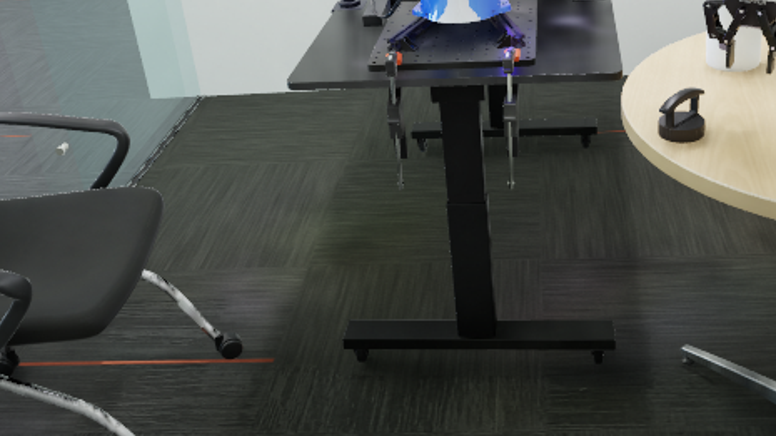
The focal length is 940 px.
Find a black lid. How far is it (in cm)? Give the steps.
Pixel: (691, 122)
Endpoints: (681, 90), (681, 143)
Span in pixels = 143 - 90 = 53 px
Actual span ~ 7.7 cm
Distance = focal length * actual span / span in pixels = 940 * 7.7 / 53 = 136.6 cm
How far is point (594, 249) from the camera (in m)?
2.407
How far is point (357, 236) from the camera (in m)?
2.563
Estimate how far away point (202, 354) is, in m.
2.148
